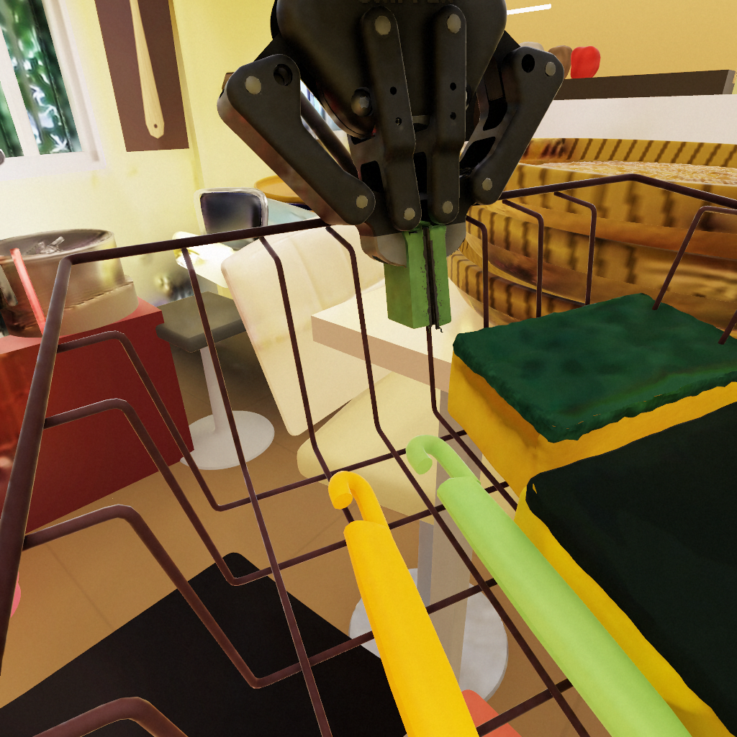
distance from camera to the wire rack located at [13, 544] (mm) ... 73
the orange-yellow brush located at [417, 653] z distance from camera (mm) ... 110
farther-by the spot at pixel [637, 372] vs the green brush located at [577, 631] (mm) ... 65
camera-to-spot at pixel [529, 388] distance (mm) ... 169
